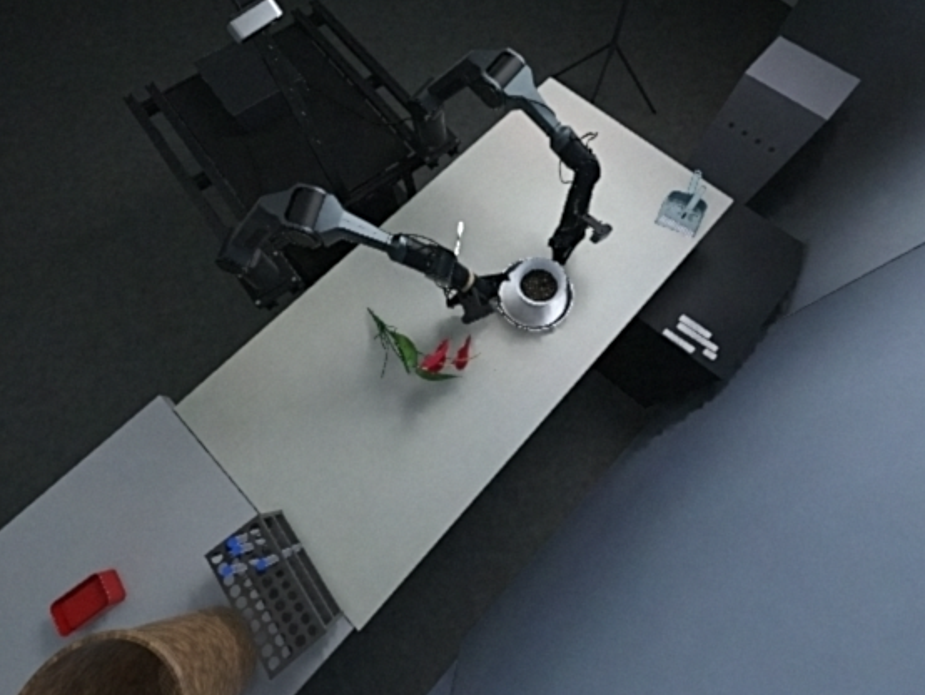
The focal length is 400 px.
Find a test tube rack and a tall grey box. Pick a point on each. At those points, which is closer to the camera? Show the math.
Test tube rack: at (306, 618), depth ≈ 80.1 cm
Tall grey box: at (772, 109), depth ≈ 120.8 cm
Depths: 80.1 < 120.8
Answer: test tube rack
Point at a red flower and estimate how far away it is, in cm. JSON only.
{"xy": [433, 363], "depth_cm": 82.1}
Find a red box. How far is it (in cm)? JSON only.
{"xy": [69, 608], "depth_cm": 79.8}
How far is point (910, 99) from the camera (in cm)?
100.3
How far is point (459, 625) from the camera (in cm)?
145.2
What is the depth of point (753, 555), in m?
0.516
